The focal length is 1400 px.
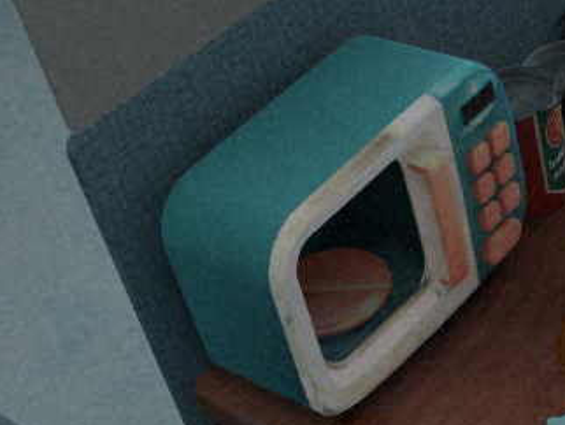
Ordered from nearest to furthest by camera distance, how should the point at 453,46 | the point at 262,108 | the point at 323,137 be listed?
the point at 323,137, the point at 262,108, the point at 453,46

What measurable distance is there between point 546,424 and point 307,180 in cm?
19.7

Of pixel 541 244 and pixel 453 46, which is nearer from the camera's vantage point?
pixel 541 244

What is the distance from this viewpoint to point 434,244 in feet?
2.82

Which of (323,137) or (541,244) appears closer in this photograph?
(323,137)

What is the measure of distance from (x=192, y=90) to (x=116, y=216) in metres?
0.09

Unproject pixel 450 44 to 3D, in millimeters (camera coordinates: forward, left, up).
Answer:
(1007, -120, 120)

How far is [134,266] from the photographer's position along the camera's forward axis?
85.6 centimetres

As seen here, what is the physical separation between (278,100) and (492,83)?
0.428 feet

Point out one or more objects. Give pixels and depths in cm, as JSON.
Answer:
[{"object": "teal toy microwave", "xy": [353, 171], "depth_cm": 78.3}]

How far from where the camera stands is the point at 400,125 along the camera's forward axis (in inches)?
31.75

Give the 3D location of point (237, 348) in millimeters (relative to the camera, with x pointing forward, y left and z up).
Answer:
(841, 27, -81)

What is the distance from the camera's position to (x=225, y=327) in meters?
0.83

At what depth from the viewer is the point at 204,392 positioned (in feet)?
2.96

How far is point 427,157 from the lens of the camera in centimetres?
81.7

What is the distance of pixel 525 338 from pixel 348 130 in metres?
0.18

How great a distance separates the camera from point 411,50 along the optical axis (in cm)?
87.2

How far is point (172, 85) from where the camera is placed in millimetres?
839
